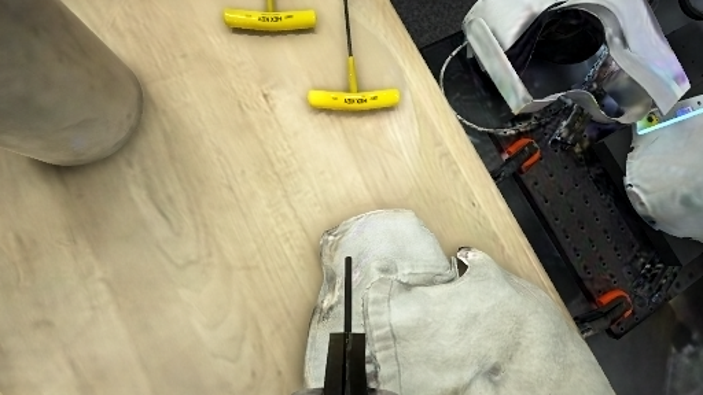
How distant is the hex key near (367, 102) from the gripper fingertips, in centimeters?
20.5 centimeters away.
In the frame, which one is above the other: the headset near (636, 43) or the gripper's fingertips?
The headset near (636, 43) appears above the gripper's fingertips in the frame.
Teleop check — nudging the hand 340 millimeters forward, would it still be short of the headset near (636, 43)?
Nope
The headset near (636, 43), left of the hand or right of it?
Easy: right.
